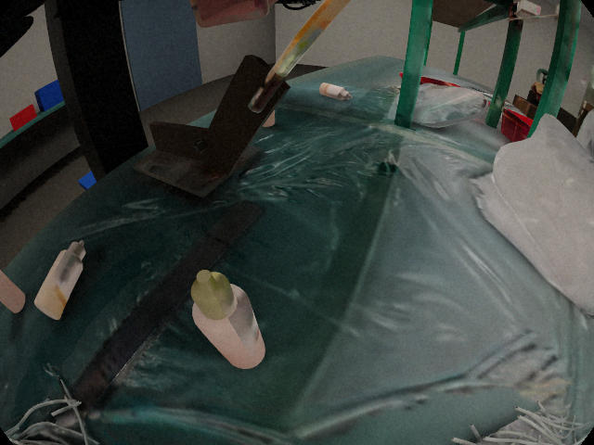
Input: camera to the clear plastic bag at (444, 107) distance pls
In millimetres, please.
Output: ~467 mm.
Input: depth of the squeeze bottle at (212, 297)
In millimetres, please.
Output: ~104 mm.
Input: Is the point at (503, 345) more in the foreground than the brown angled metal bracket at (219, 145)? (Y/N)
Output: Y.
